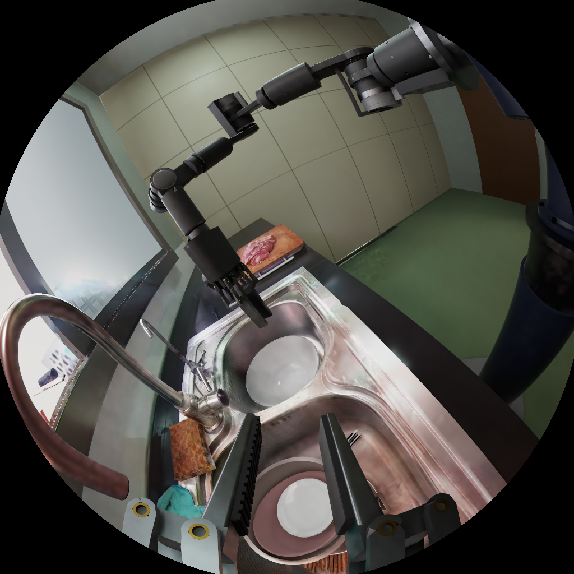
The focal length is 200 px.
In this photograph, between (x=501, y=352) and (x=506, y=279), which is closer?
(x=501, y=352)

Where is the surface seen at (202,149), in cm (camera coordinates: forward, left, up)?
(36.6, 19.3, 31.4)

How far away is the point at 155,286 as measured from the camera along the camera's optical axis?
69.2 centimetres

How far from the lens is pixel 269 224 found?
122.9 cm

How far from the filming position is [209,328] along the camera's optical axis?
585mm

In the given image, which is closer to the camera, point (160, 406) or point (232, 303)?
point (232, 303)

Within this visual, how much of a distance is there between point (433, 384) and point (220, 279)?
0.359 m

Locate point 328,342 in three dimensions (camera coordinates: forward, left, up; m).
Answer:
(0.362, -0.077, -0.102)

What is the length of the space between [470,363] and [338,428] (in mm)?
1094

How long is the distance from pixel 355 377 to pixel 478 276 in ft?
4.765

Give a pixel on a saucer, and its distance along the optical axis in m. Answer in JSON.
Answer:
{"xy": [308, 496], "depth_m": 0.207}

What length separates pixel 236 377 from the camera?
473 millimetres

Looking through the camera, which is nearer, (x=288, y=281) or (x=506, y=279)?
(x=288, y=281)

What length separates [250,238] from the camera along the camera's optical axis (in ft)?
3.885

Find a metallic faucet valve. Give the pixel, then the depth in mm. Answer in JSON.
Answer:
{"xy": [220, 400], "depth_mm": 284}

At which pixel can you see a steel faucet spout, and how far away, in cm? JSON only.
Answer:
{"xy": [66, 309], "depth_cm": 13.2}

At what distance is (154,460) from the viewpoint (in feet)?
0.870

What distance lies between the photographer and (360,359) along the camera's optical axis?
0.951 feet

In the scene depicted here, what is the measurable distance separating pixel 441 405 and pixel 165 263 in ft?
3.558

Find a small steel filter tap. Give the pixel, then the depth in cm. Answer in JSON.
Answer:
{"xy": [148, 332], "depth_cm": 24.8}

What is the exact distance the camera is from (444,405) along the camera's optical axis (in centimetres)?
16.7
